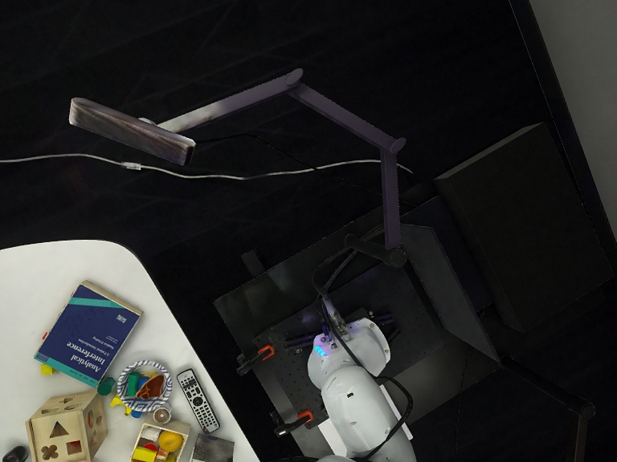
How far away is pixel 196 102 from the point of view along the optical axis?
76.64 inches

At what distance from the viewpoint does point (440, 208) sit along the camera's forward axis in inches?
46.32

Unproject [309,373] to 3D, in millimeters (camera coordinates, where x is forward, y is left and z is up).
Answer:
(1103, -3, -371)

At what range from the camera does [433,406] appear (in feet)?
4.04

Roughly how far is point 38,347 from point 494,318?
1.29 meters

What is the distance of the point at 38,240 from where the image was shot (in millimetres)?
1885

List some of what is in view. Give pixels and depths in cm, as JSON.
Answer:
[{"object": "book", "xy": [87, 311], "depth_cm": 117.5}, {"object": "dark grey panel", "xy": [425, 236], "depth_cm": 96.7}, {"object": "patterned bowl", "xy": [165, 388], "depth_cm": 124.2}, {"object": "wooden shape sorter cube", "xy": [56, 439], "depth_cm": 110.3}, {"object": "dark box", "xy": [525, 225], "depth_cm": 113.9}, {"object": "remote", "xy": [194, 385], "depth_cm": 125.4}]

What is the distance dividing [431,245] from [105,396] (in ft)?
3.35

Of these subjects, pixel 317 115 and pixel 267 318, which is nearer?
pixel 267 318

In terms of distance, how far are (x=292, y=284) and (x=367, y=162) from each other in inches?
43.24

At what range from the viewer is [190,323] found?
6.567 feet

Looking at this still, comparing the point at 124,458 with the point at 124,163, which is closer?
the point at 124,458

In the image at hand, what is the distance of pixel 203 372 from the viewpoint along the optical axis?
127.7 centimetres

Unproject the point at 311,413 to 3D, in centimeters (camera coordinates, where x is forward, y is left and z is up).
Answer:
(115.4, -0.8, -49.8)

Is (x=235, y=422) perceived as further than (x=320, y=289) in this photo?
Yes

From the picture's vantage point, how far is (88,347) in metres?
1.18

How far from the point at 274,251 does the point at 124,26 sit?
3.981 feet

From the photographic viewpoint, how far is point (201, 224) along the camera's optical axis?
1.98 metres
